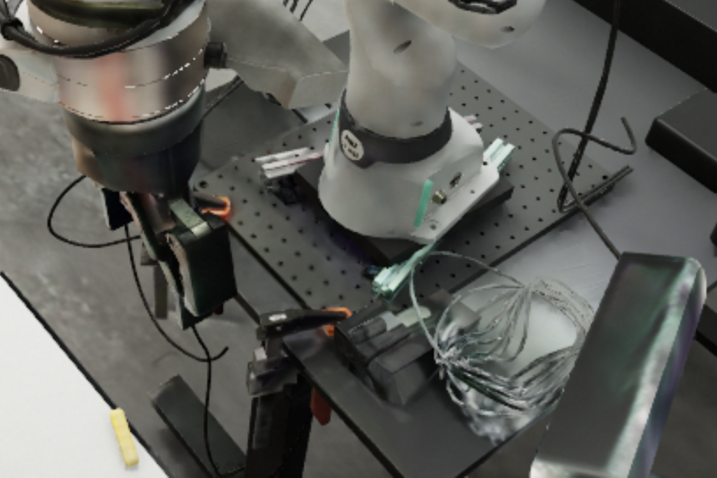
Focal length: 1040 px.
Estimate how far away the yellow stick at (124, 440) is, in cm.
95.2
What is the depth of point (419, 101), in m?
1.061
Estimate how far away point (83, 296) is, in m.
2.105
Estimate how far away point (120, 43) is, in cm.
46.2
